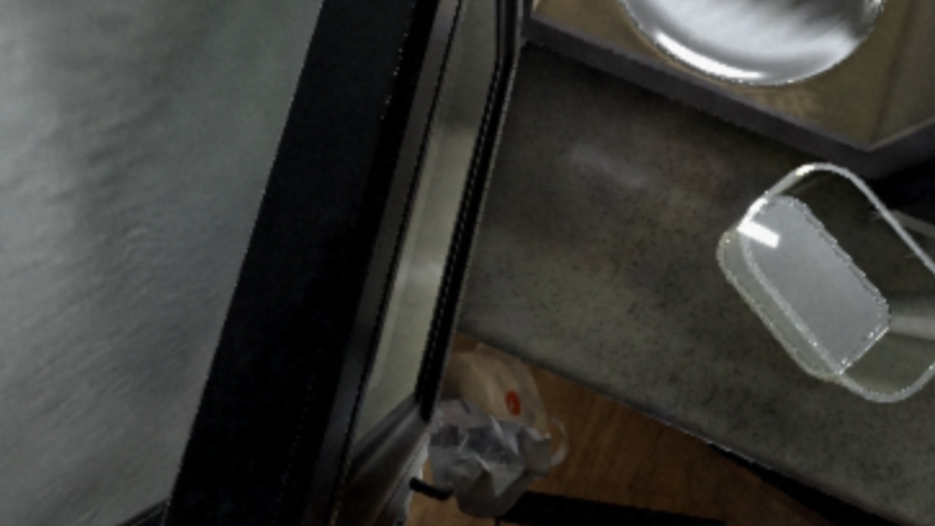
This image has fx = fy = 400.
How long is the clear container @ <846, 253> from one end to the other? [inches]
approximately 7.9 in
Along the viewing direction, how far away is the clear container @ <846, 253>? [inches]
approximately 15.5 in
